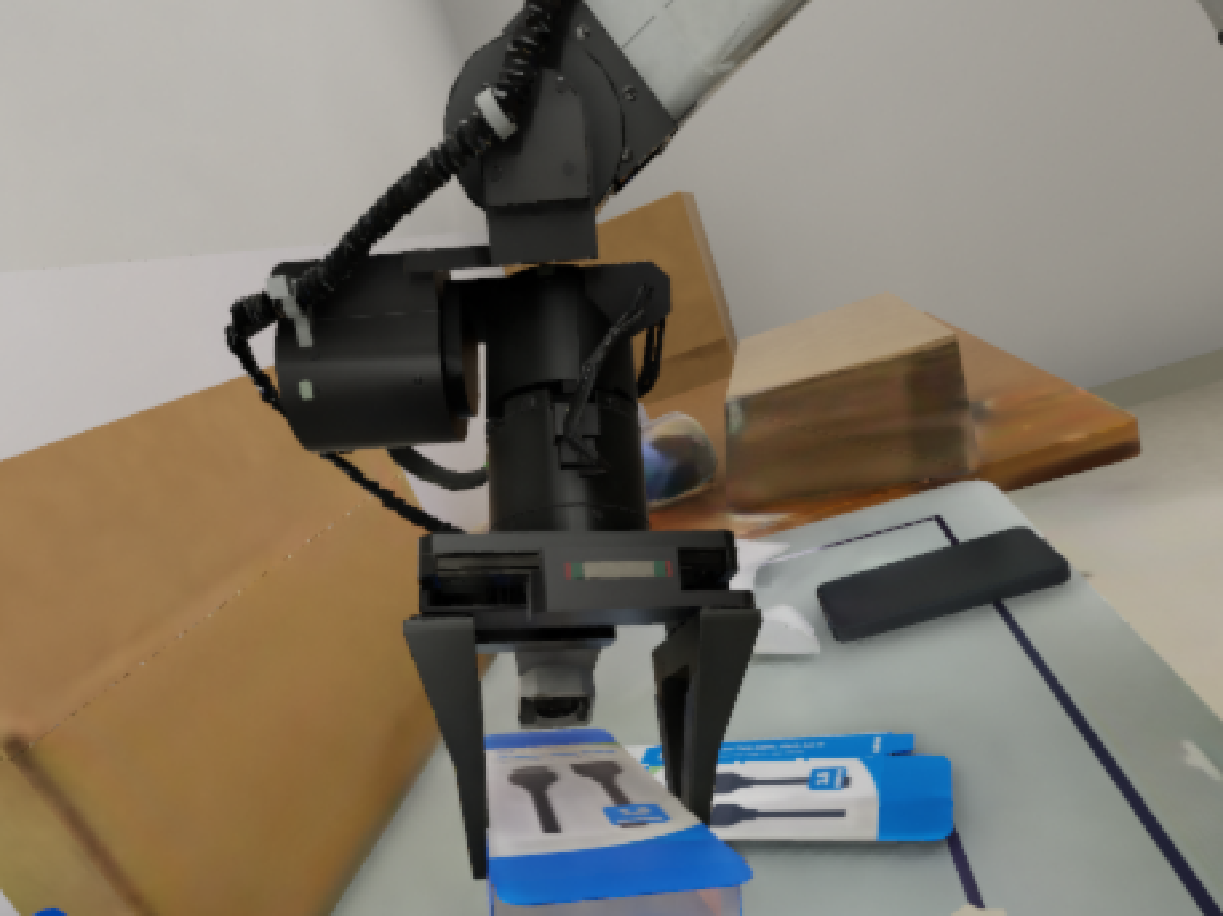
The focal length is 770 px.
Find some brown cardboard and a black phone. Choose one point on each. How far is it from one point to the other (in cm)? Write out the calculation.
Brown cardboard: pixel (826, 353), depth ≈ 81.1 cm
Black phone: pixel (986, 572), depth ≈ 55.1 cm
Difference across the image ≈ 22.1 cm
Depth difference = 81.1 − 55.1 = 26.0 cm
Total distance = √(difference across the image² + depth difference²) = √(22.1² + 26.0²) = 34.1 cm
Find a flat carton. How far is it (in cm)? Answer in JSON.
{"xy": [911, 791], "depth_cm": 40.3}
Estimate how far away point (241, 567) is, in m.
0.51
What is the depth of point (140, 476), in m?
0.46
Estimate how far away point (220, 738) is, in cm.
45.6
